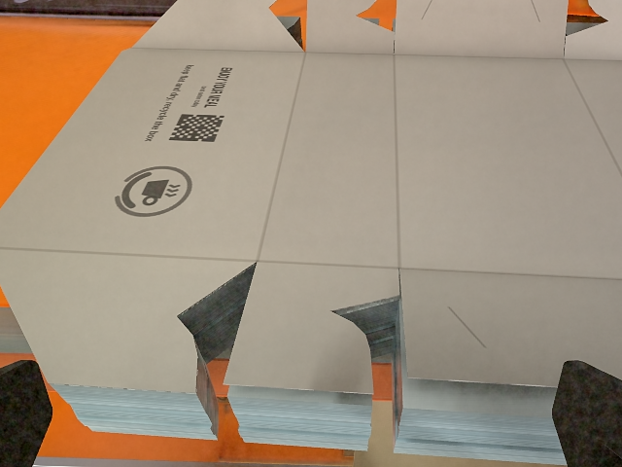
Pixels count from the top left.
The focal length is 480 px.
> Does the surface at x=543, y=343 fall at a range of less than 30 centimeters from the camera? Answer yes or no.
yes
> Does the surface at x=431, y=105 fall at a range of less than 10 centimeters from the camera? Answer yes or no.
no
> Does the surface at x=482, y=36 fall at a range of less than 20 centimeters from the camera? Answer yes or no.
no
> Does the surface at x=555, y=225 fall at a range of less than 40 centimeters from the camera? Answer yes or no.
yes
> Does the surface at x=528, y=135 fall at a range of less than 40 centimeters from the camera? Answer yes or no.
yes
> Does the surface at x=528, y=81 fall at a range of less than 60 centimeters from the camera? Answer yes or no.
yes
